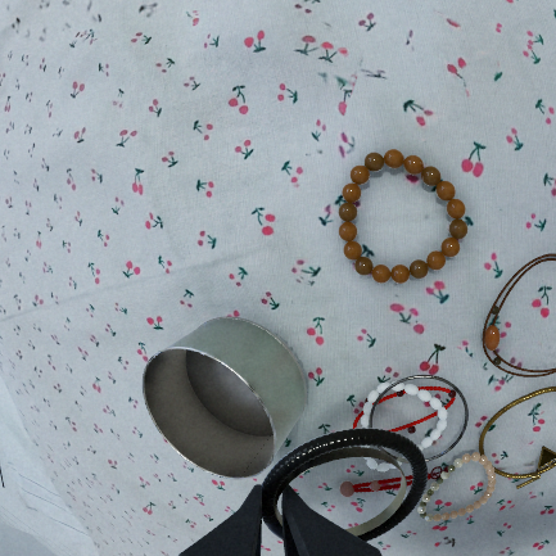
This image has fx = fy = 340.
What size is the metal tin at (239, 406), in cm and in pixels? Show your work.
True size ≈ 8.4 cm
Endpoints: (175, 342), (279, 446)
Size in the image = √((279 − 175)² + (446 − 342)²) = 147 px
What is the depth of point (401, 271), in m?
0.170
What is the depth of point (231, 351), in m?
0.188
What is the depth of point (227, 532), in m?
0.088
